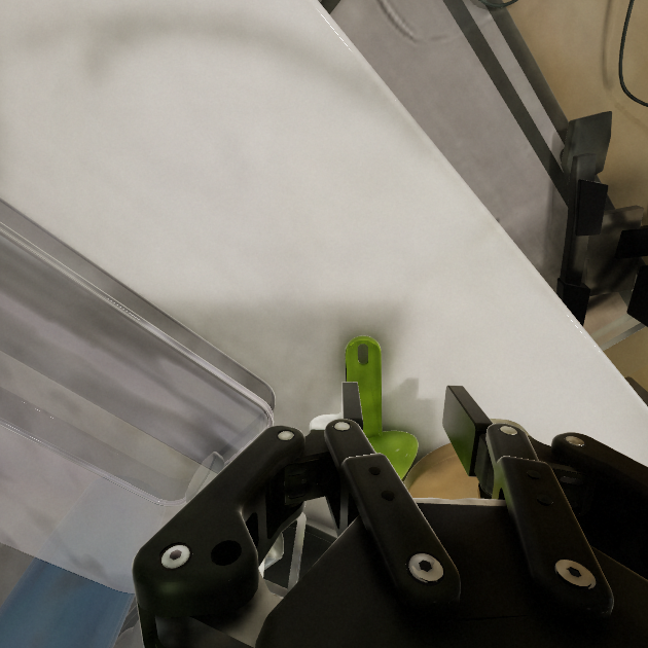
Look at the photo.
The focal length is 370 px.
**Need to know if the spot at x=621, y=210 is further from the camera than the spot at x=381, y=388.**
yes

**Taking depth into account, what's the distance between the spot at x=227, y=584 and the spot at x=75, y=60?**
The distance from the spot at x=227, y=584 to the spot at x=75, y=60 is 17.4 cm.

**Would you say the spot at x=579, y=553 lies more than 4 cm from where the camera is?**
yes

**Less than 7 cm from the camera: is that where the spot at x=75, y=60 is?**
no

